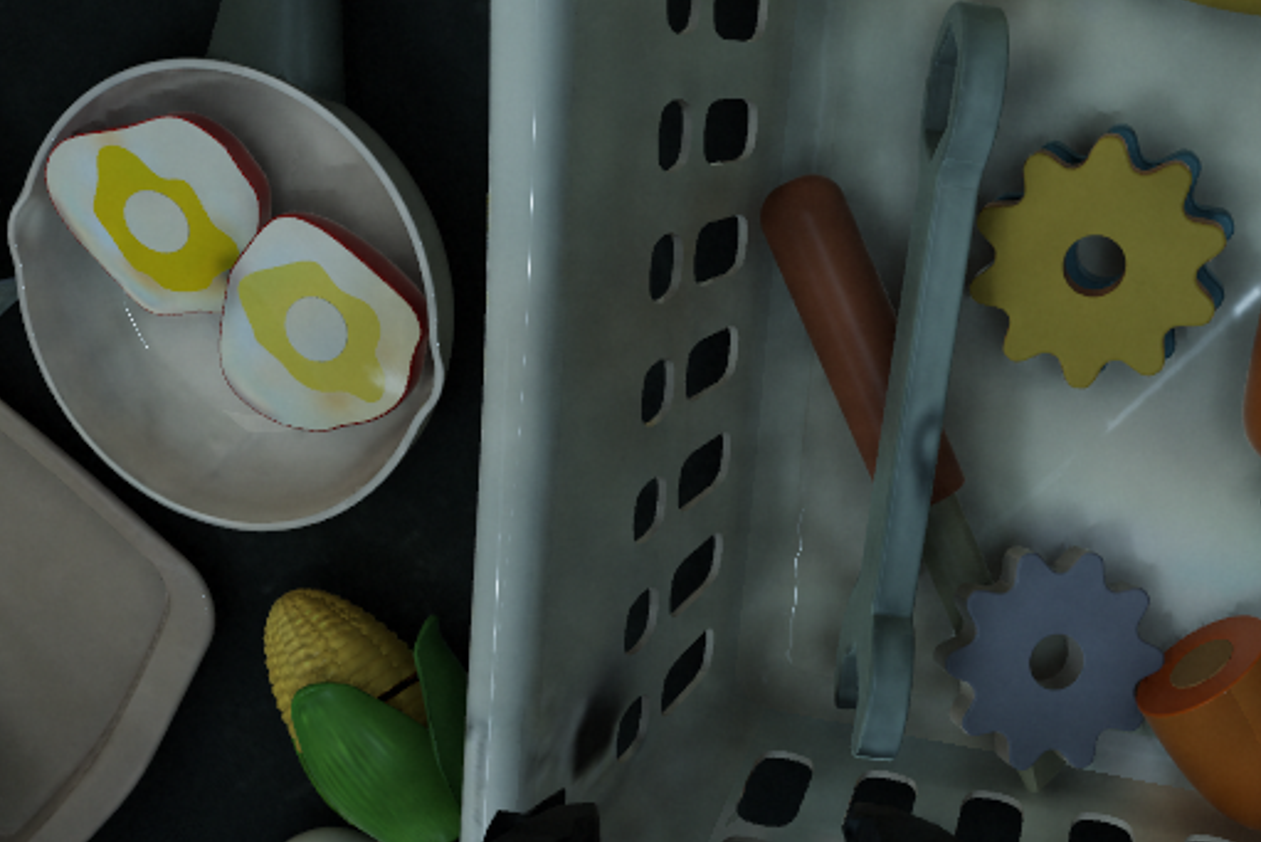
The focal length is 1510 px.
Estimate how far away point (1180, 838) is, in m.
0.354
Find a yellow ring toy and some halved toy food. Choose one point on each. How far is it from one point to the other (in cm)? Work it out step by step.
Yellow ring toy: pixel (1124, 188), depth ≈ 31.3 cm
Halved toy food: pixel (346, 346), depth ≈ 37.0 cm
Difference in the image plane ≈ 17.7 cm
Depth difference = 37.0 - 31.3 = 5.7 cm
Distance = √(difference in the image plane² + depth difference²) = √(17.7² + 5.7²) = 18.6 cm
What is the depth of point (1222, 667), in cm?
33.5
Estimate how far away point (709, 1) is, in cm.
29.5
